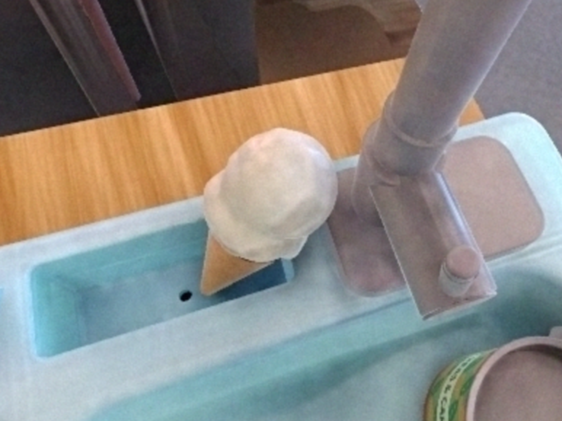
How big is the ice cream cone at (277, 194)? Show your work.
Real size: about 4.6 cm
Edges: (208, 225), (334, 170)
Size in the image = sqrt((334 - 208)^2 + (225 - 170)^2) = 137 px
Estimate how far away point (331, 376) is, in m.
0.213
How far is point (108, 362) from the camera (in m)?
0.158
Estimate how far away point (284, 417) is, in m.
0.207
